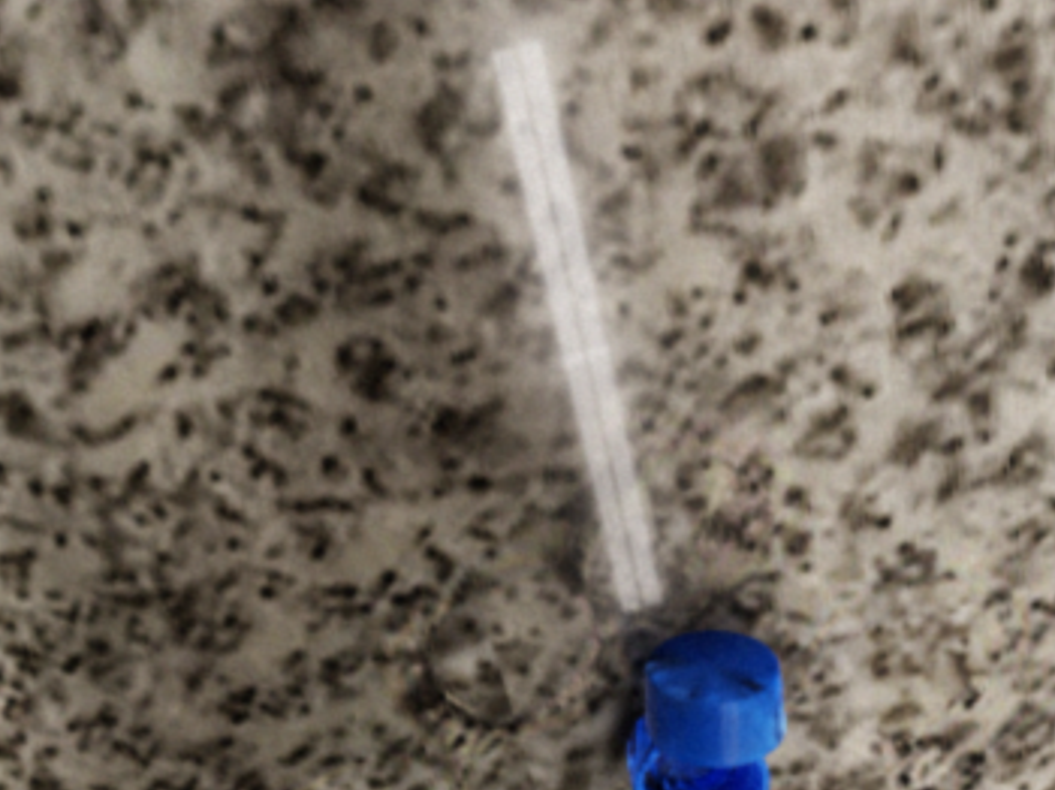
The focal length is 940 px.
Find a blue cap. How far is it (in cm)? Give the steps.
Pixel: (700, 725)
Edge pixels: (645, 699), (783, 699)
Apparent size = 783 − 645 = 138 px
Physical size ≈ 1.9 cm
Depth = focal length × physical size / apparent size = 940 × 1.9 / 138 = 12.9 cm
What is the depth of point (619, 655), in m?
0.15
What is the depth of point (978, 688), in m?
0.15
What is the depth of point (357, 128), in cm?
12.2
